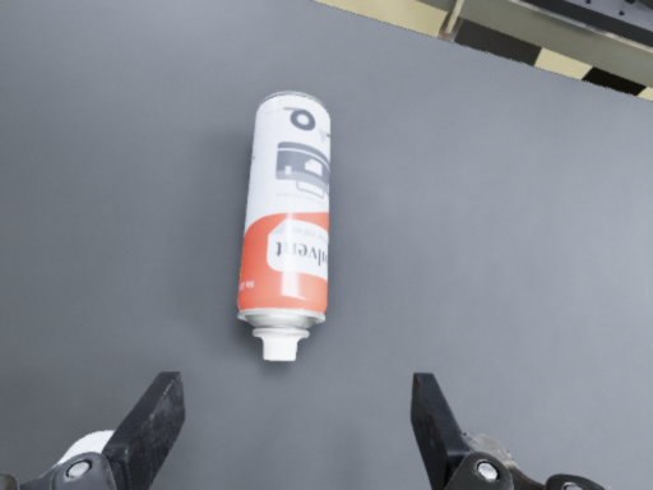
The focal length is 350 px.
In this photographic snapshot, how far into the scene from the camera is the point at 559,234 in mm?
261

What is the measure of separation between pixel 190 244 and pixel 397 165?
163 millimetres

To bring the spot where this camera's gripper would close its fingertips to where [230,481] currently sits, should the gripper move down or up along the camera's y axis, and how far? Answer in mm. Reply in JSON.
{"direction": "down", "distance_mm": 83}

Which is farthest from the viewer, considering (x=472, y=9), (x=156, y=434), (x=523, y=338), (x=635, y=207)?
(x=472, y=9)

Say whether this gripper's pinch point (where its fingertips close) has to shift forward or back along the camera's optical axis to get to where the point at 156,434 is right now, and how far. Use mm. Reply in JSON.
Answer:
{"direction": "back", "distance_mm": 35}

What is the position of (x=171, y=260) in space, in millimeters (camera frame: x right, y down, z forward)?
(-106, 11, 242)

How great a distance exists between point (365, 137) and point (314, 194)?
9.7cm

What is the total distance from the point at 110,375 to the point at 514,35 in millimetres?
450

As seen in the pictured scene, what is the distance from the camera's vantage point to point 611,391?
227 mm

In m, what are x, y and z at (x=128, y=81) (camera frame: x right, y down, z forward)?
(-0.162, -0.133, 0.289)

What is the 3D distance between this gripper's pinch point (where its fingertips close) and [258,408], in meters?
0.09

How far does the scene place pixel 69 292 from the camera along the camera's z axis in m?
0.23

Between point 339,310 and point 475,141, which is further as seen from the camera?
point 475,141

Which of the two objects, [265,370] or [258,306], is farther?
[265,370]

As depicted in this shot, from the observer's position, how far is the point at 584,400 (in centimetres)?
22.4

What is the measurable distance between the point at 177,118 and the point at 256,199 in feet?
0.42

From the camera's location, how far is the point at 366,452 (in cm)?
21.0

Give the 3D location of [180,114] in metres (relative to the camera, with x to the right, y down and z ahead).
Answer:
(-0.116, -0.103, 0.280)

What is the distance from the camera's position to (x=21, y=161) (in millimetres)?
261

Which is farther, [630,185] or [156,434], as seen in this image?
[630,185]

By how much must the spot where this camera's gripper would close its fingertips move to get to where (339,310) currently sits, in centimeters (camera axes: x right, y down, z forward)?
(2.0, -0.8, 9.0)

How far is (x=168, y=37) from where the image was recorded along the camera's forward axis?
30.5cm

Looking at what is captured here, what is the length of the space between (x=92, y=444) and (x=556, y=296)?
269 millimetres

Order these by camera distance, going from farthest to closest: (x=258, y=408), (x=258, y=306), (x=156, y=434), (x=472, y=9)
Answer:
(x=472, y=9), (x=258, y=408), (x=258, y=306), (x=156, y=434)

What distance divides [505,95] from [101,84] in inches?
13.15

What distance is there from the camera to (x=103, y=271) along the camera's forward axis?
238 millimetres

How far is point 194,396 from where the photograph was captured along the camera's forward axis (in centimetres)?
21.6
